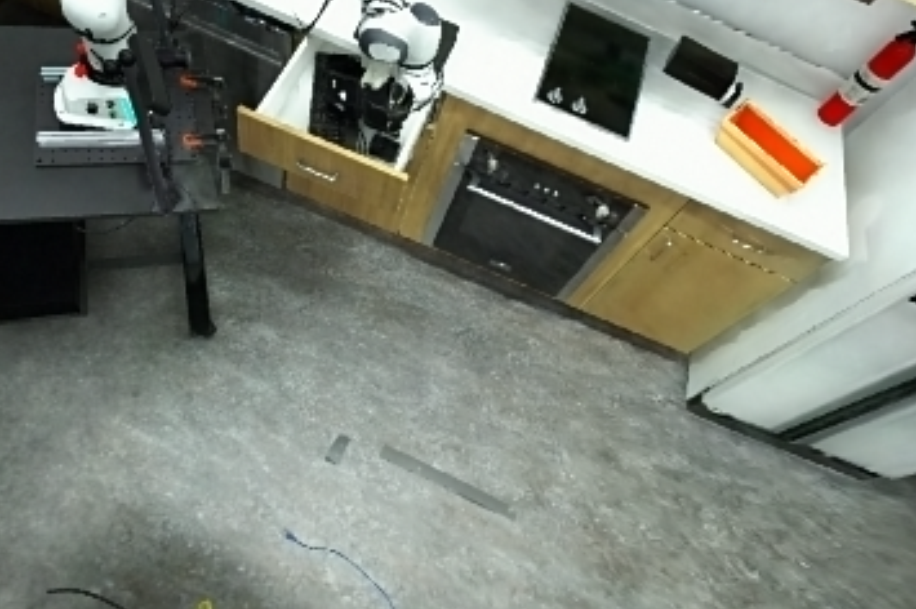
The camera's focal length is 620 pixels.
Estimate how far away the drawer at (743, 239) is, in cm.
187.7
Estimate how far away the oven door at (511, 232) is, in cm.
210.2
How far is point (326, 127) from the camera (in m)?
1.690
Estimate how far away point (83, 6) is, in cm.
114.6
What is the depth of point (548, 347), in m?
2.388
